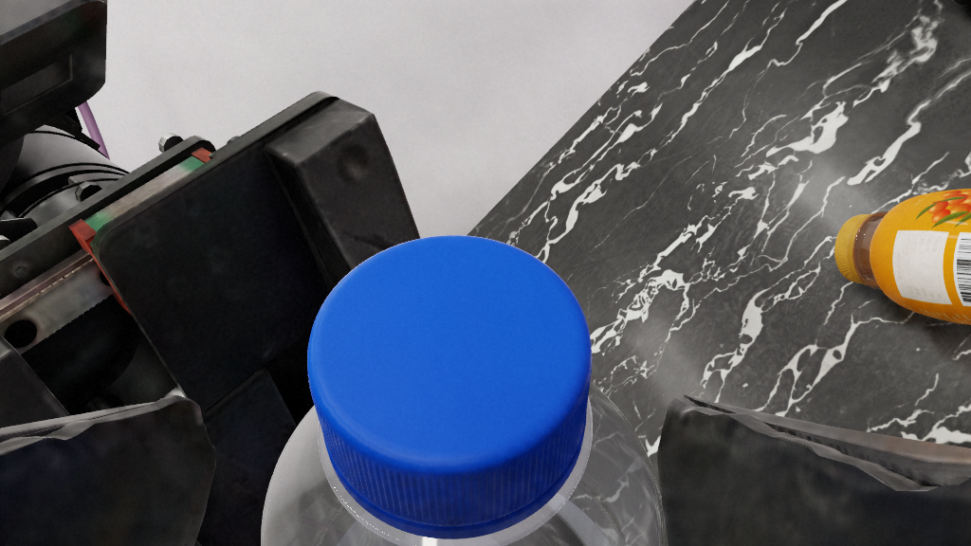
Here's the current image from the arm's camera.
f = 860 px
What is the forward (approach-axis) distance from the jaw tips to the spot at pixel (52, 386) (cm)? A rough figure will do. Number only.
5
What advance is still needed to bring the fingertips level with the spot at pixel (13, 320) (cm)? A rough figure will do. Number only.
4
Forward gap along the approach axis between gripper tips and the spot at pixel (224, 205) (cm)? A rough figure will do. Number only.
6
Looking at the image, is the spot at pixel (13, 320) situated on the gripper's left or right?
left
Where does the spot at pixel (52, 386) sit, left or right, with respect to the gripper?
left
